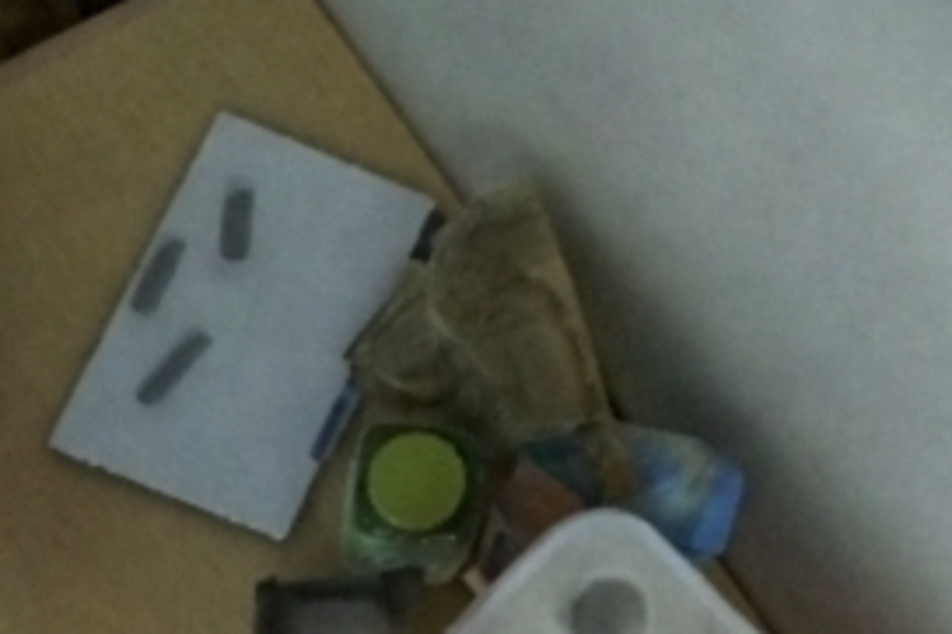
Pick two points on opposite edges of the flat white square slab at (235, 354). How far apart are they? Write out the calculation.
Real size ≈ 29.6 cm
Edges: (165, 493), (336, 158)
Apparent size = √((336 − 165)² + (493 − 158)²) = 376 px
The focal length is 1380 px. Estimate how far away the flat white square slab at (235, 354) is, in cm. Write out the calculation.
Depth = focal length × real size / apparent size = 1380 × 29.6 / 376 = 108.6 cm
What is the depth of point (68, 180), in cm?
107.9
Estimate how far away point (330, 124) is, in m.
1.128
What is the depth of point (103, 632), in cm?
99.8
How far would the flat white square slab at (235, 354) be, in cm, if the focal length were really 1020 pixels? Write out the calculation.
Depth = focal length × real size / apparent size = 1020 × 29.6 / 376 = 80.3 cm
